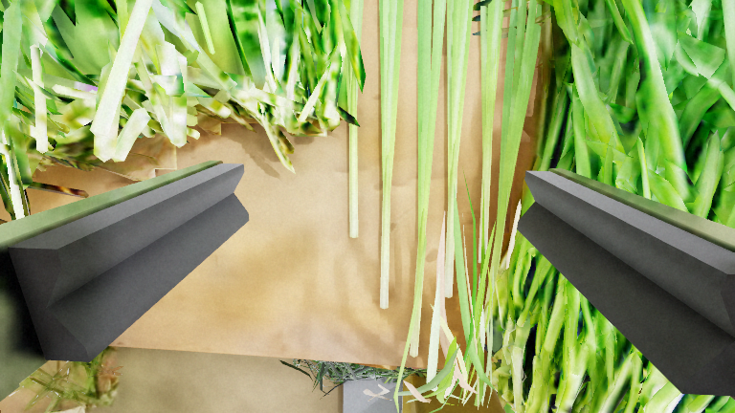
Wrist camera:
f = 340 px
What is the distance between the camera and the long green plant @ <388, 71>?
~215 mm
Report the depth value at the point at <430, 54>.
~212 mm
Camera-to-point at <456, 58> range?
~212 mm
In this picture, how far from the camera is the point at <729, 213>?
~141 mm
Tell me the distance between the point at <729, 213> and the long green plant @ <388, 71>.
~180 mm
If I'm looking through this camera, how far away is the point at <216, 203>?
~104 mm
